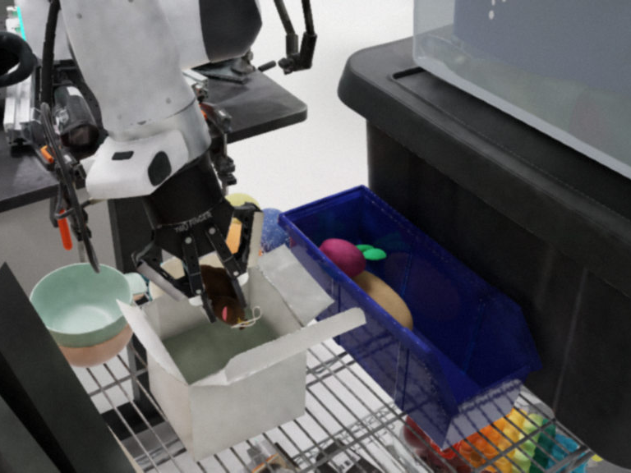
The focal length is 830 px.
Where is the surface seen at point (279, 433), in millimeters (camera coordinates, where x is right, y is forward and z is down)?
(-79, 1838, 438)

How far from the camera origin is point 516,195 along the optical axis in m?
0.812

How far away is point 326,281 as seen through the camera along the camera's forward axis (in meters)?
0.987

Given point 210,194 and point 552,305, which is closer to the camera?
point 210,194

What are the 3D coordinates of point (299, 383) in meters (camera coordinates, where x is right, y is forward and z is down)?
(-0.018, 0.906, 0.160)

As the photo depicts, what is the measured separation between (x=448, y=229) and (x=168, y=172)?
39.5cm

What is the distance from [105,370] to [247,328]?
112.8 centimetres

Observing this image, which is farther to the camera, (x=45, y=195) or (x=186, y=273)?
(x=45, y=195)

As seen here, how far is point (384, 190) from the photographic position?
3.476ft

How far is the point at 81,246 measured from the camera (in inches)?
50.70

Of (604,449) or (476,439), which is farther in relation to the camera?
(476,439)

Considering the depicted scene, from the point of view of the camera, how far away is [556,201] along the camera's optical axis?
30.57 inches

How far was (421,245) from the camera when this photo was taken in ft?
3.276

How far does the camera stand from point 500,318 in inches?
36.14

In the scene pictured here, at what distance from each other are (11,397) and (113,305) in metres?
0.370

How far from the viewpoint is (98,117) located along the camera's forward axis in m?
1.368

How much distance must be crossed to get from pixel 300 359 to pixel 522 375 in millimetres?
240
